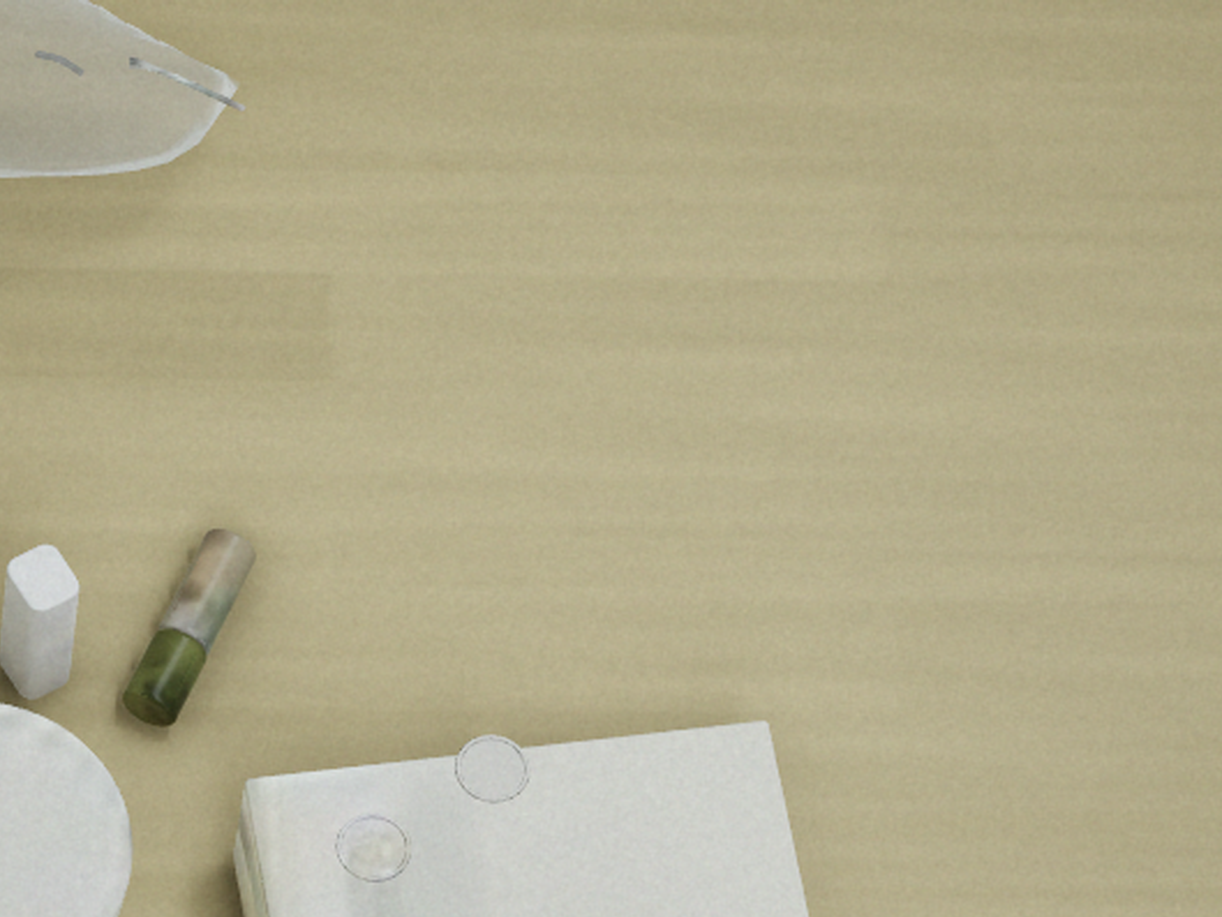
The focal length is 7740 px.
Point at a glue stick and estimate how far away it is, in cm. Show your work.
Pixel: (202, 594)
Edges: (143, 720), (236, 533)
Size in pixels = √((236 - 143)² + (720 - 533)²) = 209 px
Physical size ≈ 7.3 cm
Distance from the camera = focal length · physical size / size in pixels = 7740 · 7.3 / 209 = 270.3 cm
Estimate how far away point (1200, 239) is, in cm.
272.2
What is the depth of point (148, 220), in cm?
268.7
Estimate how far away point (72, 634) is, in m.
2.57
